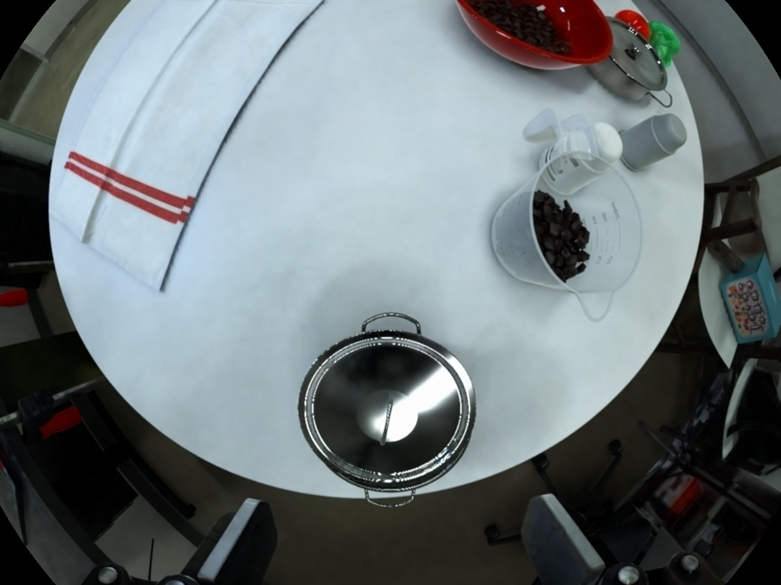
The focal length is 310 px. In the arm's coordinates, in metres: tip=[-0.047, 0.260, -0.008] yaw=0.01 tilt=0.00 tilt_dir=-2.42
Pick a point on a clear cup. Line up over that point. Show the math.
Clear cup: at (515, 242)
Spot straight below the gripper: (397, 419)
Error right in the image ≈ 0.069 m
Error up in the image ≈ 0.098 m
Image right, in the arm's axes = (cos(yaw), sin(yaw)) = (cos(0.01), sin(0.01)) = (1.000, 0.010)
Image up, in the arm's axes = (-sin(yaw), cos(yaw)) = (-0.010, 1.000)
Move = error right · image right + error up · image up = 0.069 · (1.000, 0.010) + 0.098 · (-0.010, 1.000) = (0.068, 0.099) m
Goal = tip + move = (-0.047, 0.260) + (0.068, 0.099) = (0.021, 0.359) m
Distance to move = √(0.068² + 0.099²) = 0.120 m
Already lined up (within 0.02 m)? 0.120 ≥ 0.02, so no
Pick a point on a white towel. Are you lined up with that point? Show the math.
White towel: at (164, 69)
Spot straight below the gripper: (397, 419)
Error right in the image ≈ -0.252 m
Error up in the image ≈ 0.312 m
Image right, in the arm's axes = (cos(yaw), sin(yaw)) = (cos(0.01), sin(0.01)) = (1.000, 0.010)
Image up, in the arm's axes = (-sin(yaw), cos(yaw)) = (-0.010, 1.000)
Move = error right · image right + error up · image up = -0.252 · (1.000, 0.010) + 0.312 · (-0.010, 1.000) = (-0.255, 0.309) m
Goal = tip + move = (-0.047, 0.260) + (-0.255, 0.309) = (-0.302, 0.569) m
Distance to move = √((-0.255)² + 0.309²) = 0.401 m
Lined up (within 0.02 m)? 0.401 ≥ 0.02, so no
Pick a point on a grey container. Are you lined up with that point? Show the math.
Grey container: at (659, 140)
Spot straight below the gripper: (397, 419)
Error right in the image ≈ 0.223 m
Error up in the image ≈ 0.198 m
Image right, in the arm's axes = (cos(yaw), sin(yaw)) = (cos(0.01), sin(0.01)) = (1.000, 0.010)
Image up, in the arm's axes = (-sin(yaw), cos(yaw)) = (-0.010, 1.000)
Move = error right · image right + error up · image up = 0.223 · (1.000, 0.010) + 0.198 · (-0.010, 1.000) = (0.221, 0.200) m
Goal = tip + move = (-0.047, 0.260) + (0.221, 0.200) = (0.174, 0.460) m
Distance to move = √(0.221² + 0.200²) = 0.298 m
Lined up (within 0.02 m)? 0.298 ≥ 0.02, so no
